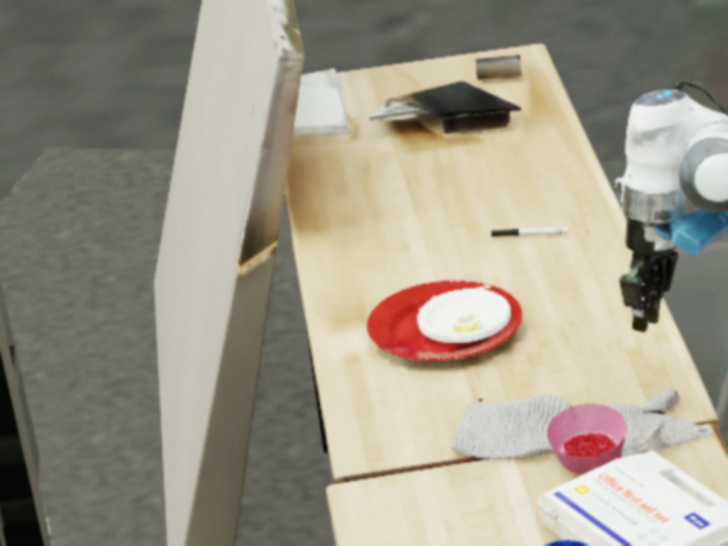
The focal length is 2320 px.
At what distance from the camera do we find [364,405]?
3683 mm

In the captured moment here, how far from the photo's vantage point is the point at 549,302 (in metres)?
3.91

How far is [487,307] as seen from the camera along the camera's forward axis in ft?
12.71

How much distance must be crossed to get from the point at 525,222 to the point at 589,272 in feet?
0.75

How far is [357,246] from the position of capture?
4.16 m

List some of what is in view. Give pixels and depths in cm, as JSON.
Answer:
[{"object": "small white plate", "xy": [495, 308], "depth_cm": 386.3}, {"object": "large flat panel", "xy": [261, 90], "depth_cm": 421.1}, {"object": "grey cloth", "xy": [507, 422], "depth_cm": 354.0}, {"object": "roll", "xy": [496, 72], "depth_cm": 470.8}, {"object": "pink bowl", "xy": [581, 420], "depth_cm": 350.9}]

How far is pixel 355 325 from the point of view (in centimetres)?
391.0

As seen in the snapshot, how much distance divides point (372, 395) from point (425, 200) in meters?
0.67

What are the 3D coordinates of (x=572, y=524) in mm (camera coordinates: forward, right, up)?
(3250, 292, -352)

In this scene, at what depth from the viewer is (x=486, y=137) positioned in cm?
449.7

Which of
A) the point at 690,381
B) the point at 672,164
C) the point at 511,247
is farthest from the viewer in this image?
the point at 511,247

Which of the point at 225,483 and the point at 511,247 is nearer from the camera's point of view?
the point at 511,247

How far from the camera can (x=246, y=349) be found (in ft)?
14.31

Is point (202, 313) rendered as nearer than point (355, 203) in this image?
No

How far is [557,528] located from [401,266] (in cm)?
88.2

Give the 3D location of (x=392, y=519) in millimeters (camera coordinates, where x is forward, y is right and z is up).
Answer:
(3398, 41, -361)

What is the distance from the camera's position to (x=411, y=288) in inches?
155.48

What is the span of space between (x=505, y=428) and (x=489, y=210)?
0.78 meters
